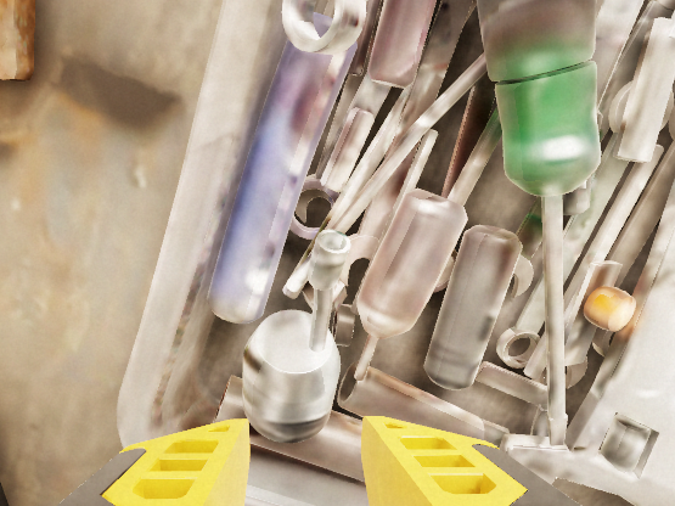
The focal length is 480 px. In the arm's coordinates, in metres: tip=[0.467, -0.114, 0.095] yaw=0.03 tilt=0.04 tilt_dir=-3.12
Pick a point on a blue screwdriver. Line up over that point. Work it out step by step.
Blue screwdriver: at (245, 256)
Spot straight below the gripper: (307, 396)
Gap right in the image ≈ -0.022 m
Gap up in the image ≈ 0.045 m
Image right, in the arm's axes = (cos(yaw), sin(yaw)) = (cos(0.03), sin(0.03)) = (1.000, 0.030)
Image up, in the arm's axes = (-sin(yaw), cos(yaw)) = (-0.030, 1.000)
Move = gap right · image right + gap up · image up = -0.022 · (1.000, 0.030) + 0.045 · (-0.030, 1.000) = (-0.023, 0.044) m
New position = tip + move = (0.467, -0.114) + (-0.023, 0.044) = (0.444, -0.070) m
Length of the move = √((-0.023)² + 0.044²) = 0.050 m
Lined up already (within 0.02 m)? 0.050 ≥ 0.02, so no
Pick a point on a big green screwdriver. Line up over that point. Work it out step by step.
Big green screwdriver: at (541, 56)
Spot straight below the gripper: (307, 396)
Gap right in the image ≈ 0.062 m
Gap up in the image ≈ 0.106 m
Image right, in the arm's axes = (cos(yaw), sin(yaw)) = (cos(0.03), sin(0.03)) = (1.000, 0.030)
Image up, in the arm's axes = (-sin(yaw), cos(yaw)) = (-0.030, 1.000)
Move = gap right · image right + gap up · image up = 0.062 · (1.000, 0.030) + 0.106 · (-0.030, 1.000) = (0.059, 0.108) m
New position = tip + move = (0.467, -0.114) + (0.059, 0.108) = (0.526, -0.006) m
Length of the move = √(0.059² + 0.108²) = 0.123 m
Lined up already (within 0.02 m)? 0.123 ≥ 0.02, so no
